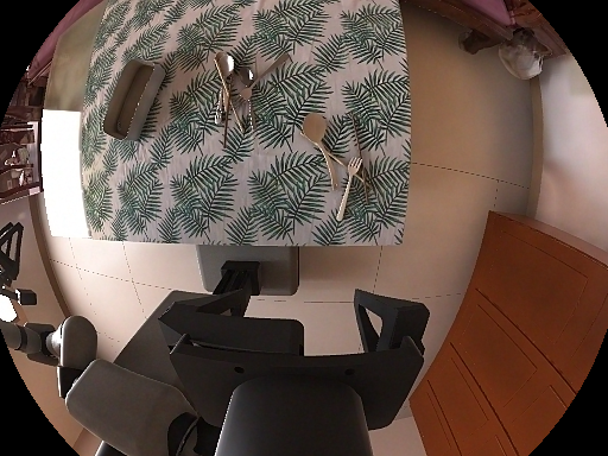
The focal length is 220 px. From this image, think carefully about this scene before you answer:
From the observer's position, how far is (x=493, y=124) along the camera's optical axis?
0.883 m

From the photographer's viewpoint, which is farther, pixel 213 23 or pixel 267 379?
pixel 213 23

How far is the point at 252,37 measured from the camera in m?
0.380

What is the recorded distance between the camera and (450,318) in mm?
1289

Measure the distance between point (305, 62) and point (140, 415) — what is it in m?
0.692

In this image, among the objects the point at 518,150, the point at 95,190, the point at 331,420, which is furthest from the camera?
the point at 518,150

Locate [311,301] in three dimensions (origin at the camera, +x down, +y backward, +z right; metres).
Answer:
(0.415, -1.206, 0.044)

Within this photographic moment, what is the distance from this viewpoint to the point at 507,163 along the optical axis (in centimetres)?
95.0

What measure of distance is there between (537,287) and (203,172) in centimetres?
143.7

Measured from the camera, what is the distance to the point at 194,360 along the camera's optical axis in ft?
0.217

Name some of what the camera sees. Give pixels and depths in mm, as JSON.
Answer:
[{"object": "fork", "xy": [352, 168], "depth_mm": 471}, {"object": "grey tray", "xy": [146, 74], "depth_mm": 389}, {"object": "beige spoon", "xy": [311, 131], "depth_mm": 450}]

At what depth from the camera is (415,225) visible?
107.4 cm

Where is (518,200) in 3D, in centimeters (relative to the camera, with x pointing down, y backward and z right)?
(-19.7, -102.0, 151.0)

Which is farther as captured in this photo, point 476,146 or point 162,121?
point 476,146

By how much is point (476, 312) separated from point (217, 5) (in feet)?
6.224

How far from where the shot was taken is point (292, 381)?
0.063 meters

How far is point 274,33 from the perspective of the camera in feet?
1.243

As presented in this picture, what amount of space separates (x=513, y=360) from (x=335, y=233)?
4.103 feet
